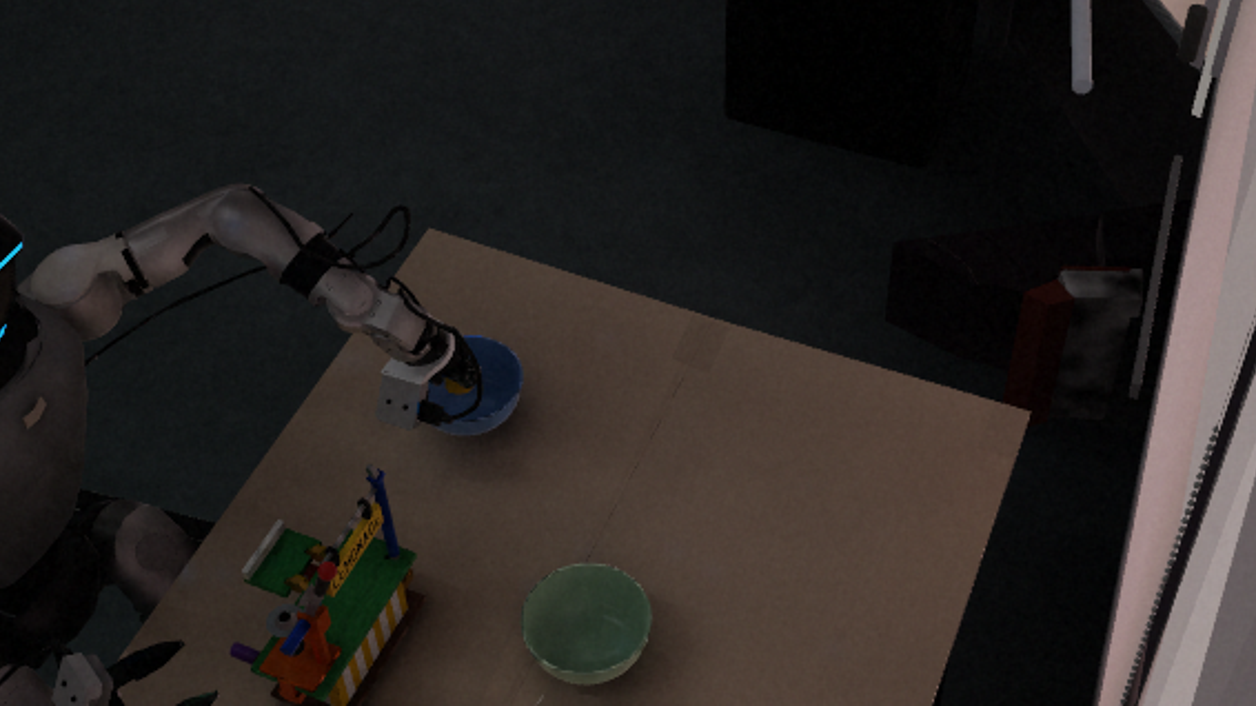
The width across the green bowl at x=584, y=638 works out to 0.13 meters.
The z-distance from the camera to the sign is 1.63 meters.
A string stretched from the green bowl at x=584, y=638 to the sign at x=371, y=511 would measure 0.27 meters.
